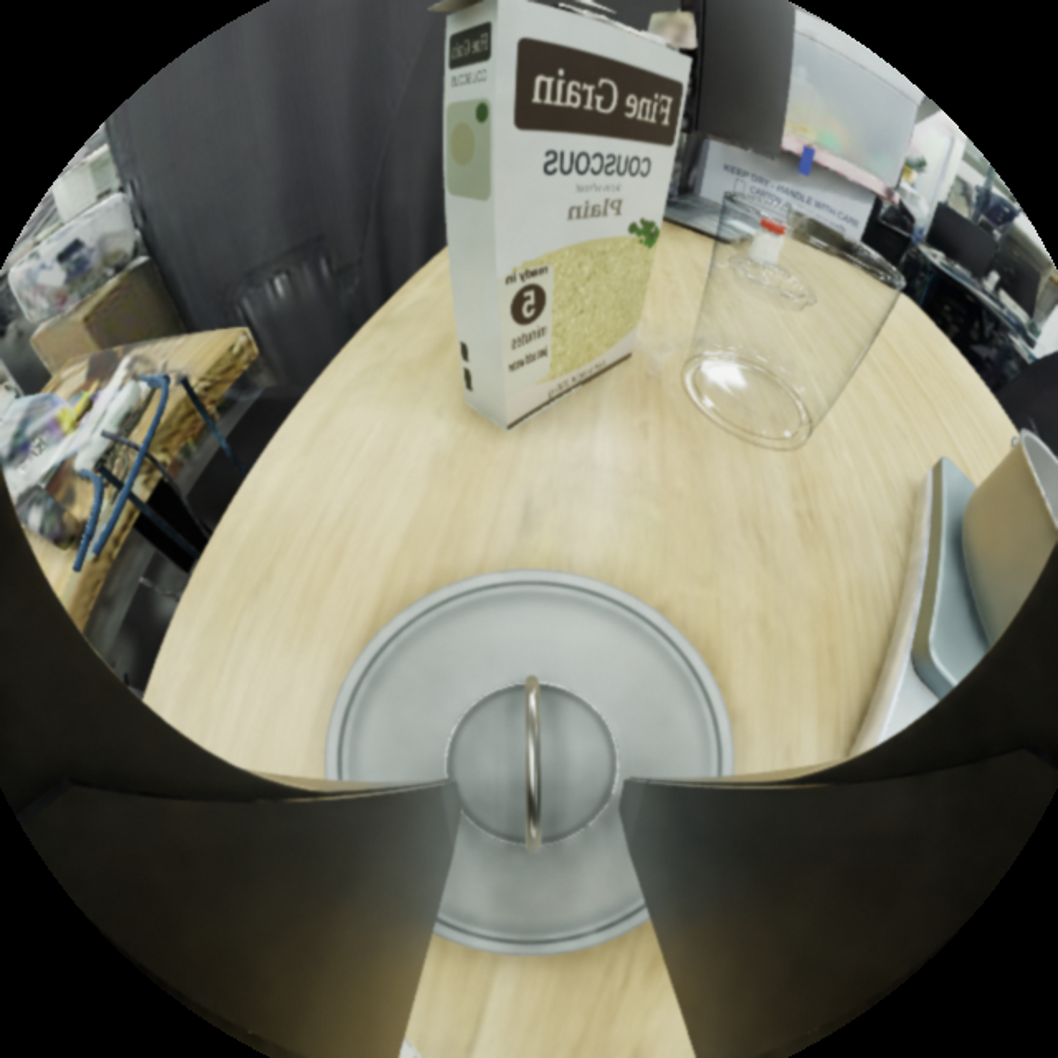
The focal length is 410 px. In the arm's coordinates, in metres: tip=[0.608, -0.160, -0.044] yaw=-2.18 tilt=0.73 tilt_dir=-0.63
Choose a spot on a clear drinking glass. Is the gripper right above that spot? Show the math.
Clear drinking glass: at (832, 296)
Going straight down, the gripper lands at: (538, 792)
Gap right in the picture ≈ 0.102 m
Gap up in the picture ≈ 0.131 m
Picture right, in the arm's axes = (cos(yaw), sin(yaw)) = (cos(-2.18), sin(-2.18)) = (-0.572, -0.820)
Picture up, in the arm's axes = (-sin(yaw), cos(yaw)) = (0.820, -0.572)
Move = gap right × picture right + gap up × picture up = 0.102 × (-0.572, -0.820) + 0.131 × (0.820, -0.572) = (0.049, -0.159) m
Goal = tip + move = (0.608, -0.160) + (0.049, -0.159) = (0.657, -0.319) m
Length of the move = √(0.049² + (-0.159)²) = 0.166 m
Lined up (within 0.02 m)? 0.166 ≥ 0.02, so no
